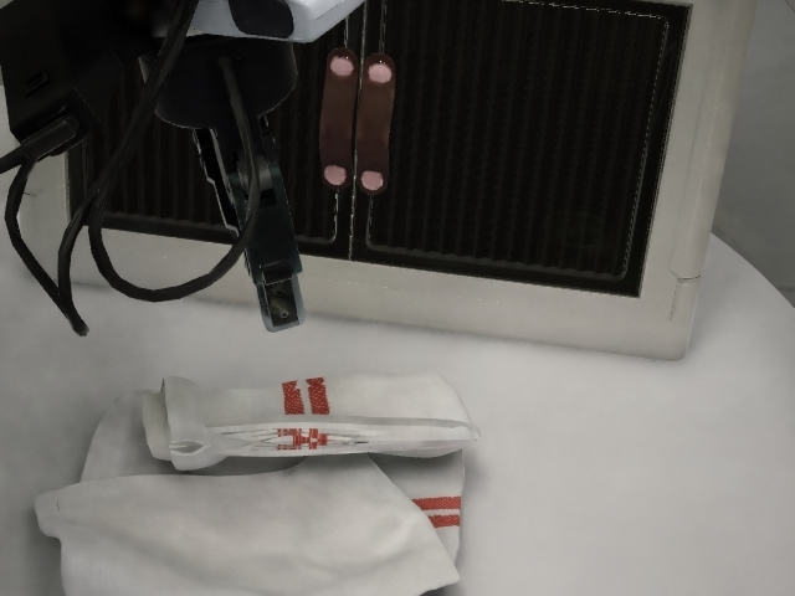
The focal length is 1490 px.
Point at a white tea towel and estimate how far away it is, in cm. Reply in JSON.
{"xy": [342, 409], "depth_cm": 85.1}
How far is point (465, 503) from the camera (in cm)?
87.3
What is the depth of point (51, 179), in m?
1.007
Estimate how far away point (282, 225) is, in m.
0.709
